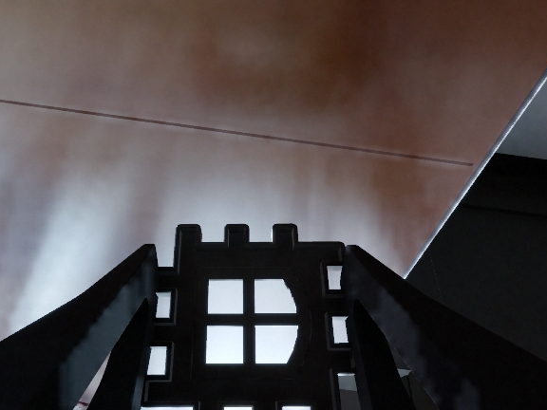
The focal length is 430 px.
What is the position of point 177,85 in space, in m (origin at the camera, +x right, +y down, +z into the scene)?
(-0.029, -0.035, 0.126)

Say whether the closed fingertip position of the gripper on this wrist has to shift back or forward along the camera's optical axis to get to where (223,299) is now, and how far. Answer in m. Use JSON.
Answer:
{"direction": "forward", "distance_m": 0.096}

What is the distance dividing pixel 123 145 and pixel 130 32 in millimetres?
41

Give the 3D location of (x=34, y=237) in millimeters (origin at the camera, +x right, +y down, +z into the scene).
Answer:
(-106, 15, 183)

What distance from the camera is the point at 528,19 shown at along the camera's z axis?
0.364ft

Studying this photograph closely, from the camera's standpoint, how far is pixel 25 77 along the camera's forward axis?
12.5 centimetres

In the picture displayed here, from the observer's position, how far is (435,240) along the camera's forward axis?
0.97m

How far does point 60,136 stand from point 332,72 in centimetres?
9.2

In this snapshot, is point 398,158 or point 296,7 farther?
point 398,158

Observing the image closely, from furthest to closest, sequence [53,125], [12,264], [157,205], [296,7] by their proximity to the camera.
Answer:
[12,264] → [157,205] → [53,125] → [296,7]

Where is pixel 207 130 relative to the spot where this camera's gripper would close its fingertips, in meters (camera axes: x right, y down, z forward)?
(-0.015, -0.040, 0.019)

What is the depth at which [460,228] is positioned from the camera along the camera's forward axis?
1013mm

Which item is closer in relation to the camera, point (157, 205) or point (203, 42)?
point (203, 42)

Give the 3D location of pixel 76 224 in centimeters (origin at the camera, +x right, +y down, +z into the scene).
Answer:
(-8.3, 0.8, 17.6)

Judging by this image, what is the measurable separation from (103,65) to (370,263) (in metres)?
0.09

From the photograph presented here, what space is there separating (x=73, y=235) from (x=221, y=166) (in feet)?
0.26

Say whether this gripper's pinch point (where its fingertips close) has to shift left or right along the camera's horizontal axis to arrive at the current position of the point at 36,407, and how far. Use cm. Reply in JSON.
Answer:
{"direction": "left", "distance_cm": 2.3}

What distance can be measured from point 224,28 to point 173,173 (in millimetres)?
57

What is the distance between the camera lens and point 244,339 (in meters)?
0.11

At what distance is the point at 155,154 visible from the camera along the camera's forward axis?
0.15 meters

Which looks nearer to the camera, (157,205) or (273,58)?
(273,58)

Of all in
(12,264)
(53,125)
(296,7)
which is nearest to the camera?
(296,7)

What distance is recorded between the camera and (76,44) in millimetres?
117

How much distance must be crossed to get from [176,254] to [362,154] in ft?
0.23

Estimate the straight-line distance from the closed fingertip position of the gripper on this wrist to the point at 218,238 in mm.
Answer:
62

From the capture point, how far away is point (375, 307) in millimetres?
93

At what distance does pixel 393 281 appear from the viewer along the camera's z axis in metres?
0.09
